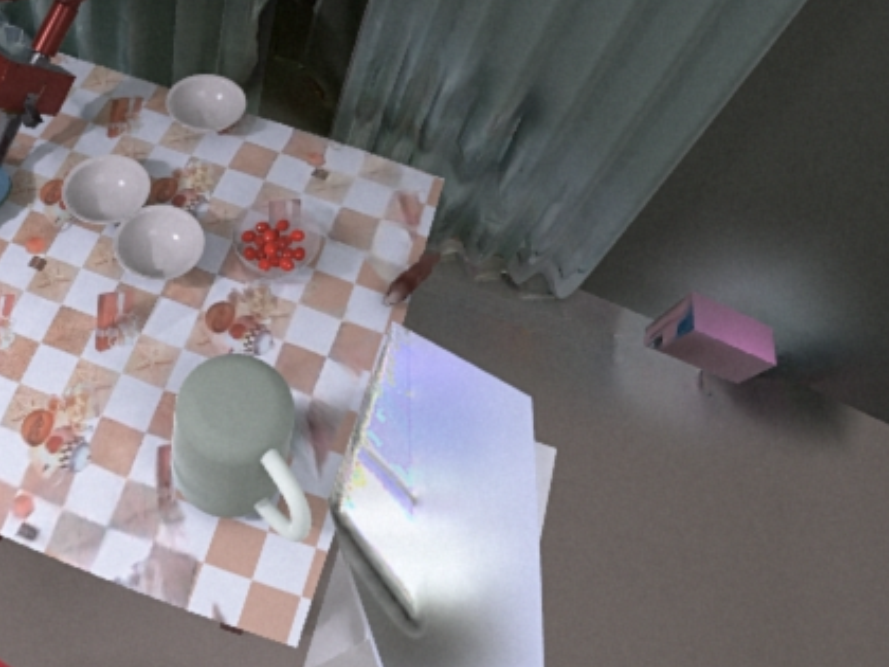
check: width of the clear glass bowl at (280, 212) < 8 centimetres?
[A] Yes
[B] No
B
